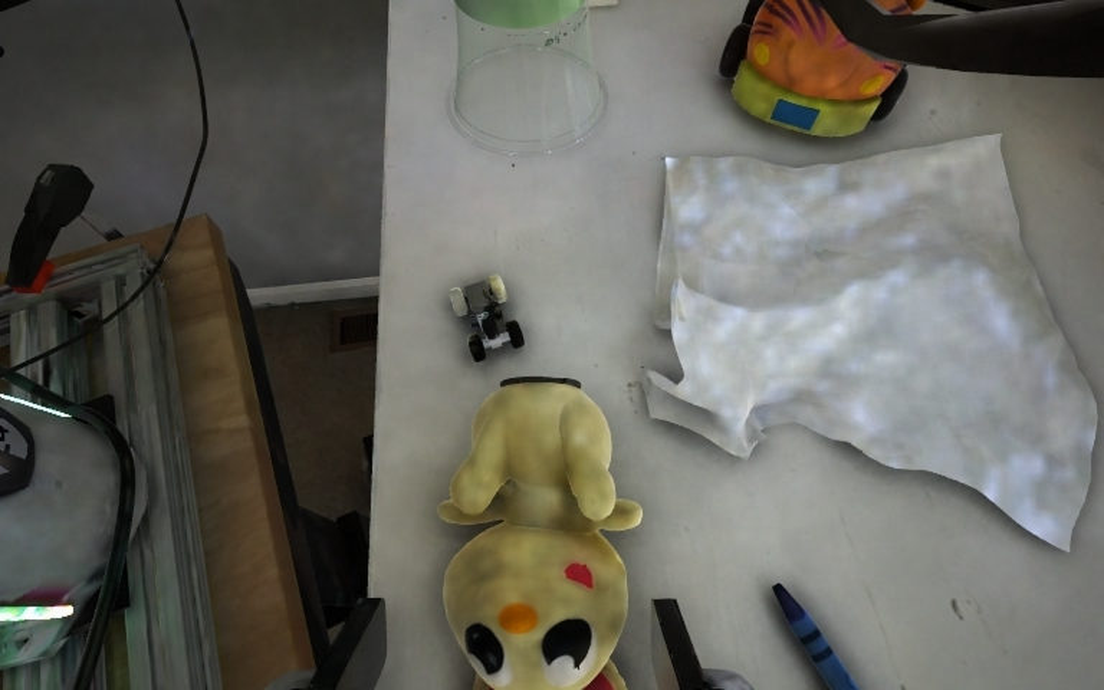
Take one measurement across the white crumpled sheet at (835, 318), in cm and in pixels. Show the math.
Real span ≈ 17.8 cm
Edges: (655, 298), (1069, 346)
Apparent span = √((1069 - 655)² + (346 - 298)²) = 417 px
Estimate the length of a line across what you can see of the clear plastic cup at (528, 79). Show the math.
Real span ≈ 8.3 cm
Edges: (454, 79), (602, 79)
Apparent span = 602 - 454 = 148 px
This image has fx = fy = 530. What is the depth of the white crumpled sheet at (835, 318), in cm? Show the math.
Depth = focal length · real span / apparent span = 530 · 17.8 / 417 = 22.6 cm
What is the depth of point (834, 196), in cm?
27.3
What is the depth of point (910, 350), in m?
0.227
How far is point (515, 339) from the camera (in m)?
0.231
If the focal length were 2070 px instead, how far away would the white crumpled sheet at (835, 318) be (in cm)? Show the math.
Depth = focal length · real span / apparent span = 2070 · 17.8 / 417 = 88.4 cm
